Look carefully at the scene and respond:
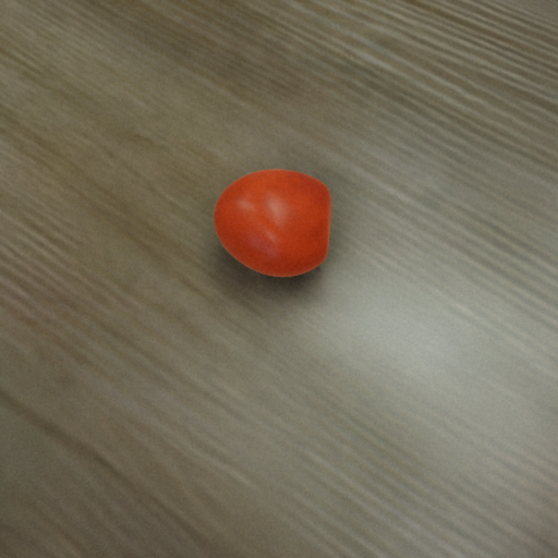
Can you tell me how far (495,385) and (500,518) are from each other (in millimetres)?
42

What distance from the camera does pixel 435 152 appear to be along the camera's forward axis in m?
0.242

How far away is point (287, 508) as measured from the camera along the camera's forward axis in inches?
7.59

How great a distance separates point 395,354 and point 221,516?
7.9 centimetres

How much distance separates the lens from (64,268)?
23.1cm

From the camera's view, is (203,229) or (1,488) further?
(203,229)

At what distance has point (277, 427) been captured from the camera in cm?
20.3

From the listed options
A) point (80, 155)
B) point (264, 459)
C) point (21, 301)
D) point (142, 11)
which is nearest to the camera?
point (264, 459)

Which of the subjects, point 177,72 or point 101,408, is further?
point 177,72

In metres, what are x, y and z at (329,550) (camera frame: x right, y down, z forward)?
(0.016, 0.084, 0.187)

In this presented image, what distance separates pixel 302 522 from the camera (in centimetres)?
19.1

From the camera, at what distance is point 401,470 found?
0.641 feet

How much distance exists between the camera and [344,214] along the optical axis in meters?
0.233

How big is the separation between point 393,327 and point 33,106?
0.593ft

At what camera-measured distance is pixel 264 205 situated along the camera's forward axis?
7.55 inches

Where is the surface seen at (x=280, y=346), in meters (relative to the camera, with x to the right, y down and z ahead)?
(0.001, 0.024, 0.214)

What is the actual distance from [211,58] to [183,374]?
0.143 meters
